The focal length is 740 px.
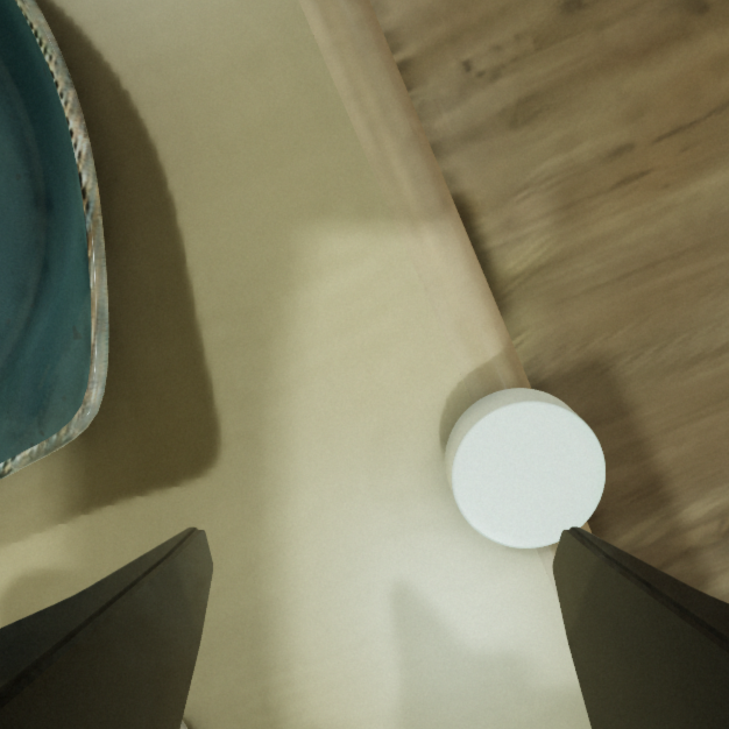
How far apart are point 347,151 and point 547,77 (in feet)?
2.678

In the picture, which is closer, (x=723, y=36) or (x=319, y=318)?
(x=319, y=318)

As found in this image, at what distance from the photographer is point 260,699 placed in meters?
0.243

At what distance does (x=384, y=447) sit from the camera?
22.7 cm

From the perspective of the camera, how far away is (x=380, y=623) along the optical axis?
23.8cm

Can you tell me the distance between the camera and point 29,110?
0.641ft

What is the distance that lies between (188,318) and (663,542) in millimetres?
984

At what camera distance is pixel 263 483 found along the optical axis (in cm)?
22.9

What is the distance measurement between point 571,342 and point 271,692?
823 mm

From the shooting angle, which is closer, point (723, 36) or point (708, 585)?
point (723, 36)

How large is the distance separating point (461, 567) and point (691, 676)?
16.0 cm

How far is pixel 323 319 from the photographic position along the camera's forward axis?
220 millimetres

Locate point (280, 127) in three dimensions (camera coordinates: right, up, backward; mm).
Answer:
(-24, 67, -211)

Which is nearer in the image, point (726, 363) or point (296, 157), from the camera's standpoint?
point (296, 157)

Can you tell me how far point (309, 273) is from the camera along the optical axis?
218mm

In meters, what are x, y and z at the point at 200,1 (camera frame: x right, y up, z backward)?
(-0.045, 0.100, -0.205)

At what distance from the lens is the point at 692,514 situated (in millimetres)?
1036
